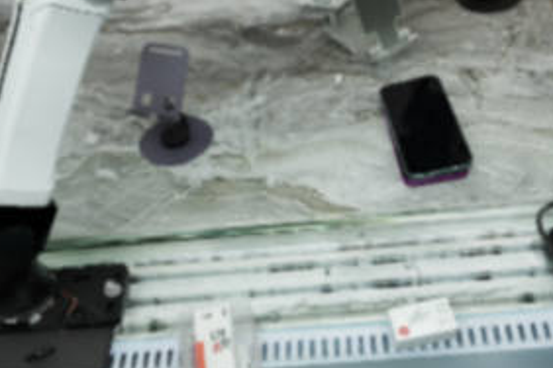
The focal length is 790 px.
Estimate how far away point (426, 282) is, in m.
0.762
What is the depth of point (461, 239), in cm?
81.3
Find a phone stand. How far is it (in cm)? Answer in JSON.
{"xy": [373, 10], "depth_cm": 94.3}
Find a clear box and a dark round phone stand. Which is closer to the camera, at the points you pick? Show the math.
Clear box: at (206, 365), depth ≈ 68.9 cm
Dark round phone stand: at (161, 139), depth ≈ 91.2 cm
Comparison: 68.9 < 91.2
Closer: clear box
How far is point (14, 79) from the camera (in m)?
0.608
